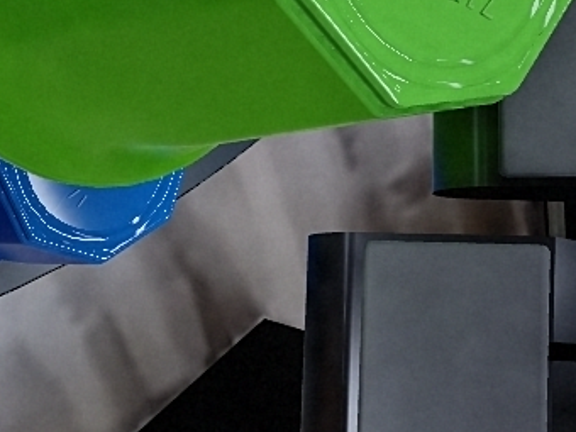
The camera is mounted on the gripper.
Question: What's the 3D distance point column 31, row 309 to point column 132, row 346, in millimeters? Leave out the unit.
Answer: 132

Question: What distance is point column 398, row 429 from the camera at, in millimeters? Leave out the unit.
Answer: 139

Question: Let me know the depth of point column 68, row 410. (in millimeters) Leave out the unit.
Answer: 1135

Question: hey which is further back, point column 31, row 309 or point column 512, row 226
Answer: point column 512, row 226

